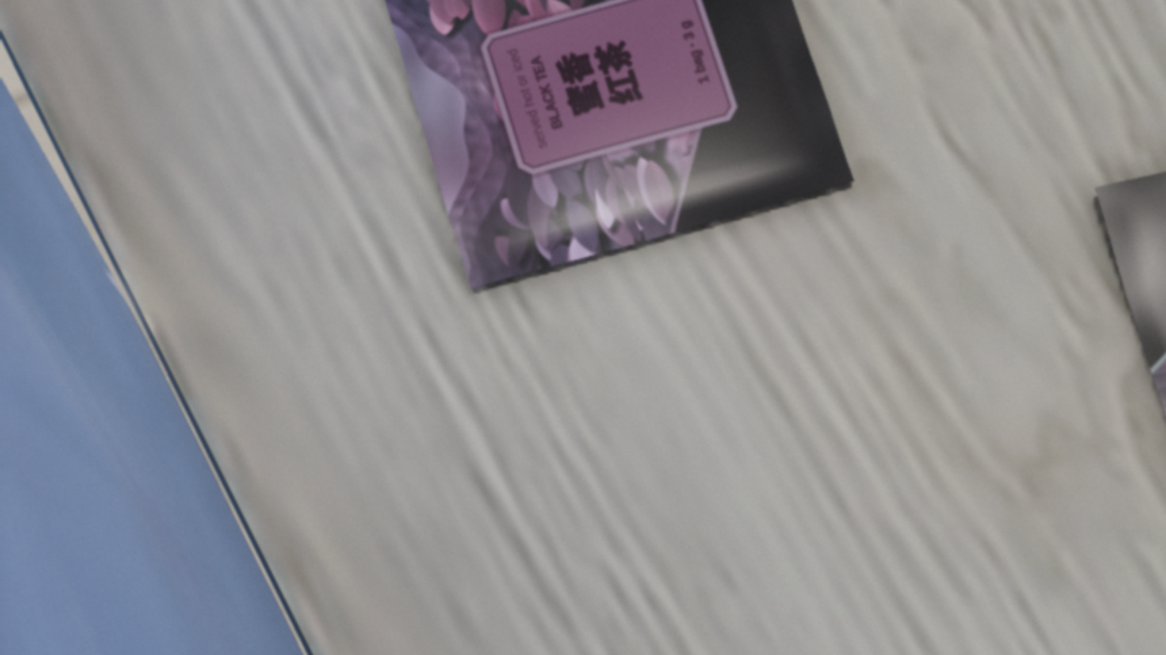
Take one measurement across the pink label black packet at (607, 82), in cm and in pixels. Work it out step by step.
Actual size ≈ 8.9 cm
Opposite edges: (425, 135), (801, 27)
Size in pixels = √((801 - 425)² + (135 - 27)²) = 391 px
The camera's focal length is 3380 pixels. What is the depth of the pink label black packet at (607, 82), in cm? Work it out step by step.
Depth = focal length × actual size / size in pixels = 3380 × 8.9 / 391 = 76.9 cm
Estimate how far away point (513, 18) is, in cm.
76.8
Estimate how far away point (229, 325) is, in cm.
74.3
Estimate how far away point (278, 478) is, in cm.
73.0
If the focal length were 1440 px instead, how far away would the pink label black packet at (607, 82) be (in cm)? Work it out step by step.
Depth = focal length × actual size / size in pixels = 1440 × 8.9 / 391 = 32.8 cm
